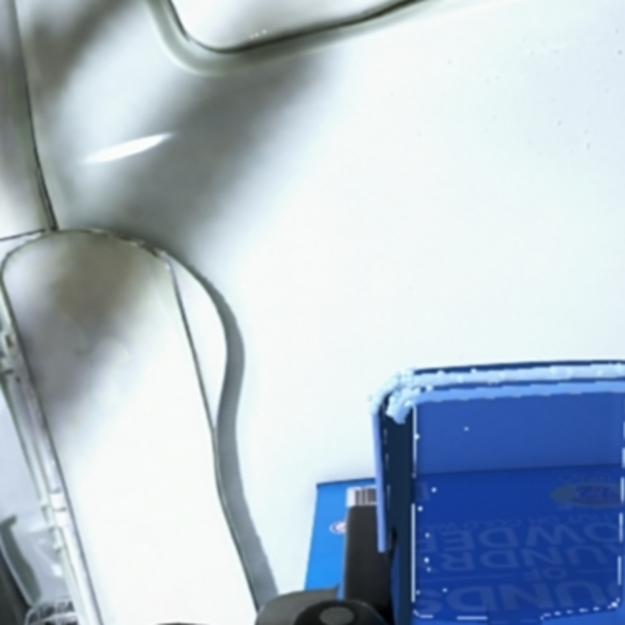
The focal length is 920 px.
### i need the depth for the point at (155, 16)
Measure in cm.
It's roughly 49.0 cm from the lens.

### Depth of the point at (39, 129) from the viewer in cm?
The depth is 48.4 cm.

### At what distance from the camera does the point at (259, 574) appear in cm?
It's 51.1 cm away.

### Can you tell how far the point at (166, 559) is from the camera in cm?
Somewhere near 49.1 cm.

